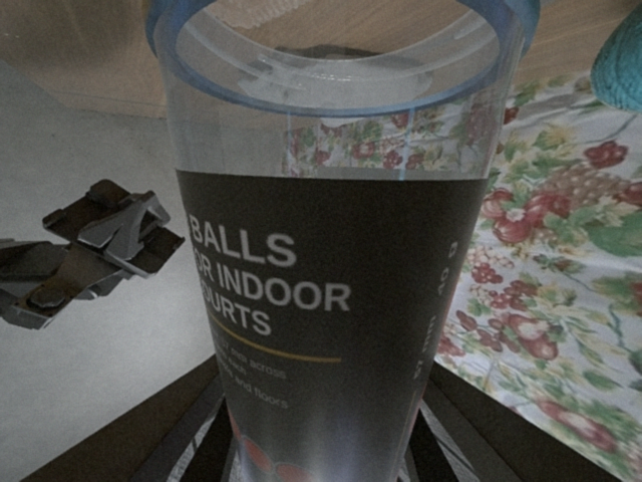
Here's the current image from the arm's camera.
For the point at x=551, y=75 versus the point at x=68, y=216, the deeper object is the point at x=551, y=75.
Out of the point at x=214, y=469 and the point at x=79, y=244, the one further from the camera is the point at x=79, y=244.
The camera depth at the point at x=181, y=270 is 0.955 m.
From the viewpoint of this photo, the point at x=263, y=448 is 0.043 m away.
Seen from the camera, the point at x=348, y=468 lies at a depth of 0.042 m.
